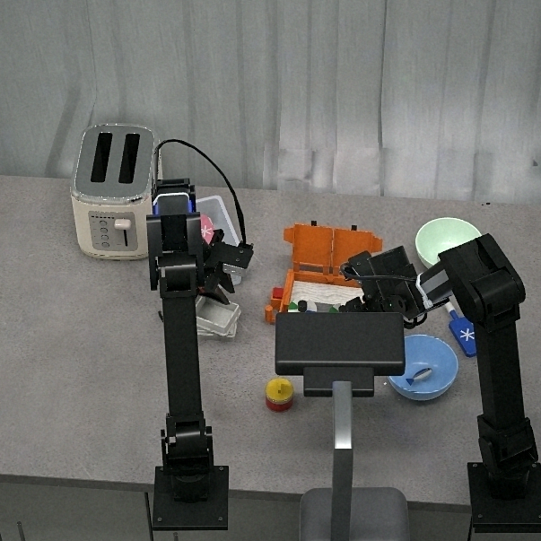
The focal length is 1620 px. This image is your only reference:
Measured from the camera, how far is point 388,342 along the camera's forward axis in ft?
8.37

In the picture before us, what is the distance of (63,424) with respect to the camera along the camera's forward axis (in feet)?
9.33

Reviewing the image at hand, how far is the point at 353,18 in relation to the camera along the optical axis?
9.418ft

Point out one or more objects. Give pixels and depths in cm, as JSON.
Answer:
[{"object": "yellow lid", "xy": [282, 387], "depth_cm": 284.6}]

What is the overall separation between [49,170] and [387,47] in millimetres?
754

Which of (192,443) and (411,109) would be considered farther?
(411,109)

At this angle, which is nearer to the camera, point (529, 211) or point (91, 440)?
point (91, 440)

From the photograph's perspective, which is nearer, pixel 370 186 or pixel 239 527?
pixel 239 527

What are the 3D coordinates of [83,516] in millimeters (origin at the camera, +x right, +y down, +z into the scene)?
(-337, 444, 2926)

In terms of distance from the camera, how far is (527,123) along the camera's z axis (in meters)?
3.03

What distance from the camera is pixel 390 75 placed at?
2.98 m

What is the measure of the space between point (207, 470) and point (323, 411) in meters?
0.37

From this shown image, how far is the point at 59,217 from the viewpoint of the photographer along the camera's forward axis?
10.373ft

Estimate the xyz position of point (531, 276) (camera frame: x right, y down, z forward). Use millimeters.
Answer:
(492, 12, 3054)

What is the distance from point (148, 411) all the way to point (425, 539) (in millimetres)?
545

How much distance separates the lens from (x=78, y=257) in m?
3.09

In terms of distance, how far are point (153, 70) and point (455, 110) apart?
22.34 inches

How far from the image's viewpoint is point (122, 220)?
117.38 inches
